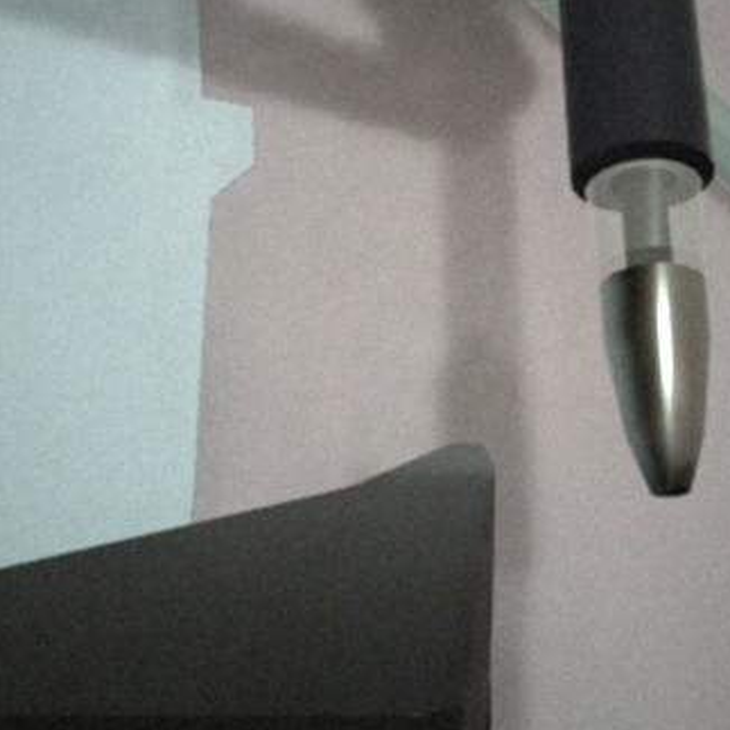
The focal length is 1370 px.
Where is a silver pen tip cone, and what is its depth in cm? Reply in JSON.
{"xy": [642, 313], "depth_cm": 9.7}
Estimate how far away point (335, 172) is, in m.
0.194
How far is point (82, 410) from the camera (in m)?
0.174
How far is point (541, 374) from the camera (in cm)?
18.0
